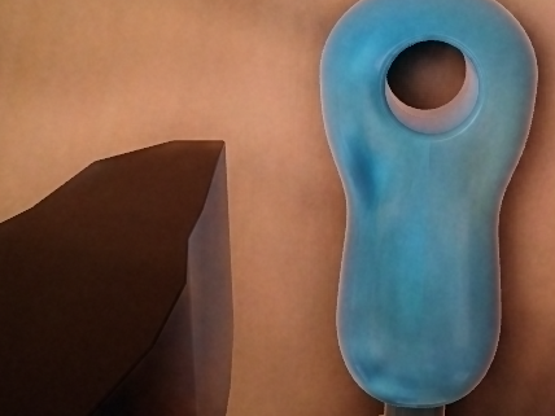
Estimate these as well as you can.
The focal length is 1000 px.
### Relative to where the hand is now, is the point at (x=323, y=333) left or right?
left

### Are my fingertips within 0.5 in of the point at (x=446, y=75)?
no

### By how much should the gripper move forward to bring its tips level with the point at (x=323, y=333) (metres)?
0.023 m

